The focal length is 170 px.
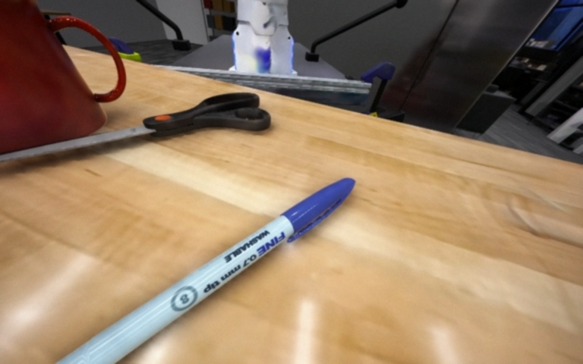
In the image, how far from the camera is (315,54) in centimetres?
72.8

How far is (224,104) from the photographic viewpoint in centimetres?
16.8

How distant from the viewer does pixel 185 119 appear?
0.469ft

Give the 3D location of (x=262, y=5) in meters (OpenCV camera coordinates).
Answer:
(-0.059, -0.357, 0.349)

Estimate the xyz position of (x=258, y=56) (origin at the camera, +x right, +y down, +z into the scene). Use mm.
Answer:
(-77, -292, 402)

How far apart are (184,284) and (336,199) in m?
0.08

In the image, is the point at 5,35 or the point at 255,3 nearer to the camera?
the point at 5,35

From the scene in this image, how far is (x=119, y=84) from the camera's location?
14.6 centimetres

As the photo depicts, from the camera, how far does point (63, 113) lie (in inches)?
4.67

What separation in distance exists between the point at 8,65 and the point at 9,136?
42 millimetres

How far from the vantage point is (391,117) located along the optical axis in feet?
1.69

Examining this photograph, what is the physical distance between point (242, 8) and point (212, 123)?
37.4cm

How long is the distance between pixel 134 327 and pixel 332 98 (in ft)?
1.67

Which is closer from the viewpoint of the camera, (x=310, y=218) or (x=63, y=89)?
(x=310, y=218)

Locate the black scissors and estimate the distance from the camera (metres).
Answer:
[228,105], 0.171 metres

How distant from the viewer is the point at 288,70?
18.13 inches

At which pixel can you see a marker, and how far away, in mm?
(129, 328), 51 mm

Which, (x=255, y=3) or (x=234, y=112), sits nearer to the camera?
(x=234, y=112)

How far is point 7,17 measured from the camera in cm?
9.1
